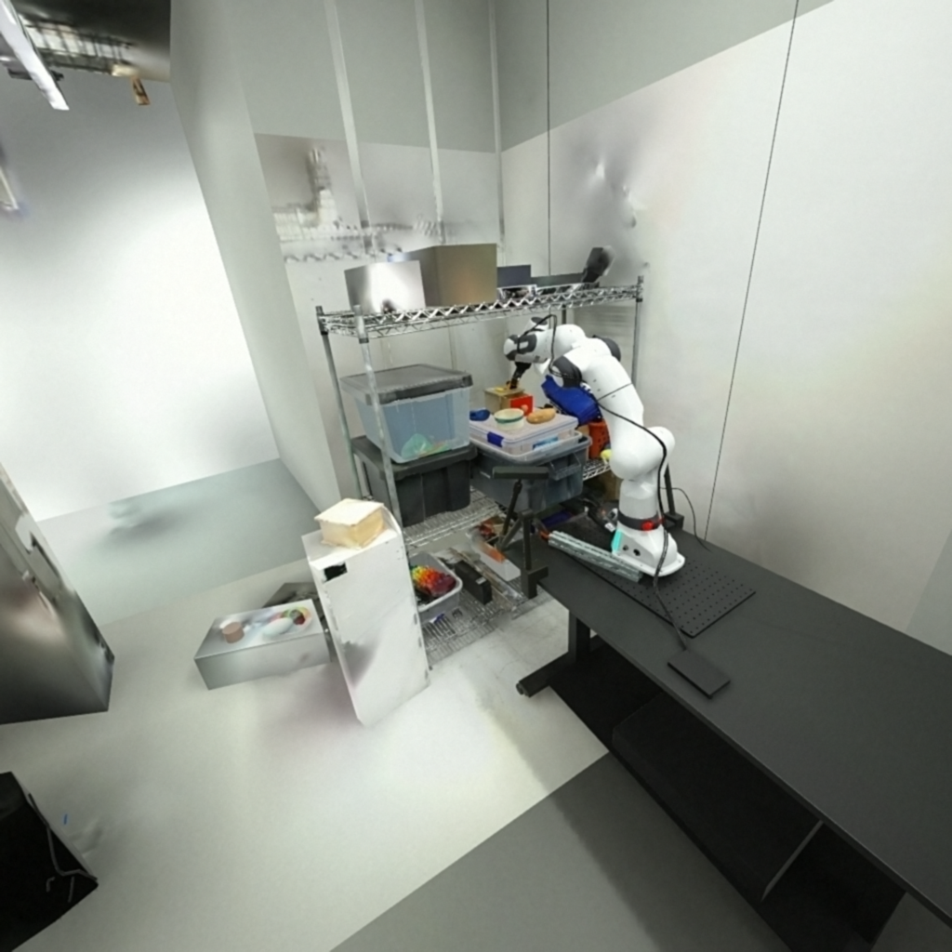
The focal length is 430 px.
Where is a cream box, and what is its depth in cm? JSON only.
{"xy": [361, 521], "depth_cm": 147.2}
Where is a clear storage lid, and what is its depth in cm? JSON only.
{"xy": [551, 427], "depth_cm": 178.7}
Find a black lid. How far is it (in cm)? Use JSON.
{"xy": [406, 383], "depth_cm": 163.1}
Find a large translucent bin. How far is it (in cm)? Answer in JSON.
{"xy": [444, 414], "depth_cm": 168.9}
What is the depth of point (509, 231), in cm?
263.5
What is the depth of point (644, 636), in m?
1.128
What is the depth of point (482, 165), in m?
2.488
